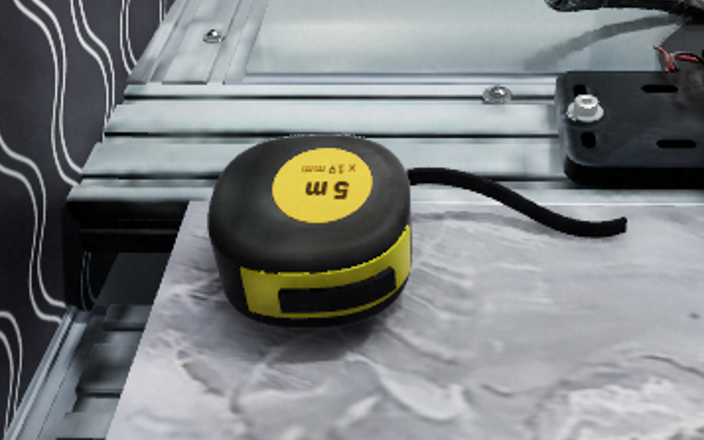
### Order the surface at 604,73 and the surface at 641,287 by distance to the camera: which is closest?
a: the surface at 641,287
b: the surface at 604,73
a

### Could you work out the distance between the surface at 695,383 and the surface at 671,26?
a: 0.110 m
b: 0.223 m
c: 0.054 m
b

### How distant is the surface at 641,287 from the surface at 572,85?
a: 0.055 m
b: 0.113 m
b

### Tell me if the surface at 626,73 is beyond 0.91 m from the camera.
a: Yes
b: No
b

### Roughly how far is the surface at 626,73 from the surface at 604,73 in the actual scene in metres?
0.010 m

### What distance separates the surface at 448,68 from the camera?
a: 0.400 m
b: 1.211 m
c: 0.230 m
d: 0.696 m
a

